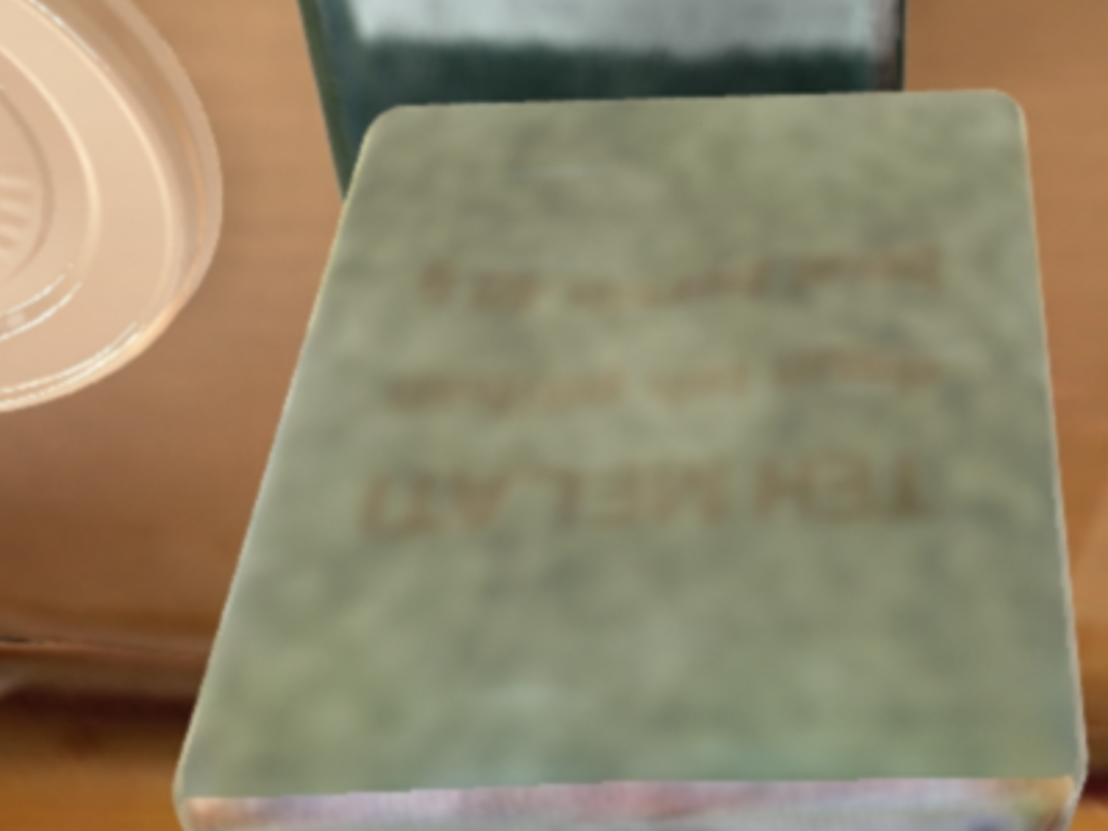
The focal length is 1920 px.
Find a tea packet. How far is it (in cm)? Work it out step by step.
Position in the image: (470, 771)
Edge pixels: (216, 637), (1074, 637)
Size in the image = 1074 − 216 = 858 px
Real size ≈ 5.0 cm
Distance from the camera = focal length × real size / size in the image = 1920 × 5.0 / 858 = 11.2 cm
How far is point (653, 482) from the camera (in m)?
0.12
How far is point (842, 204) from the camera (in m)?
0.13
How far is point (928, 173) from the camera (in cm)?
13.5
